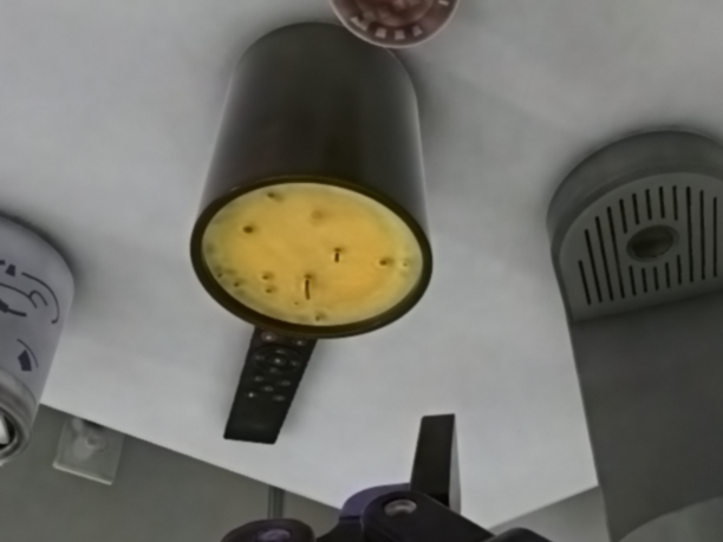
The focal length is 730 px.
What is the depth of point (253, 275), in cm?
29.1
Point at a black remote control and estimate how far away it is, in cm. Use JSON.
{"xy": [259, 417], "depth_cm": 52.5}
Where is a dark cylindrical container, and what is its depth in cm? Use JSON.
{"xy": [300, 197], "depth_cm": 26.1}
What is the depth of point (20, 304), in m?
0.358
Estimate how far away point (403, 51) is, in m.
0.317
